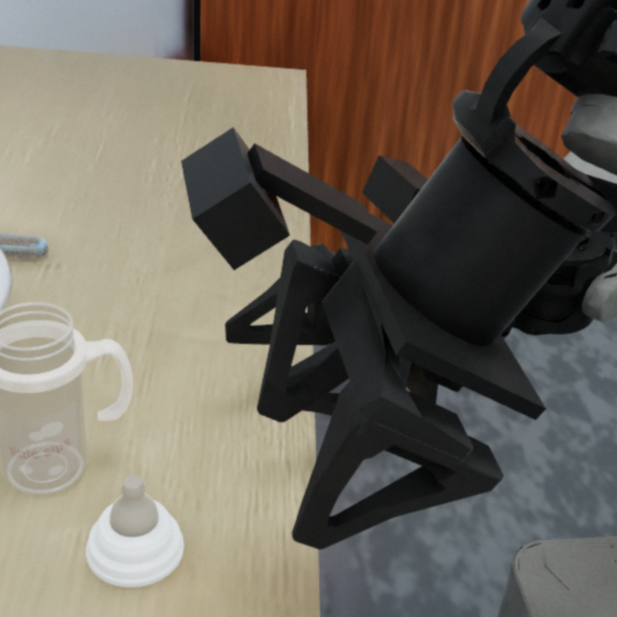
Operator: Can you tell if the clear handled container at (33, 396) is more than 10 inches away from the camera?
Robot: yes
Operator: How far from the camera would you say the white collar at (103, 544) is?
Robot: 20.1 inches
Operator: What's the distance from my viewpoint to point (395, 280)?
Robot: 13.7 inches
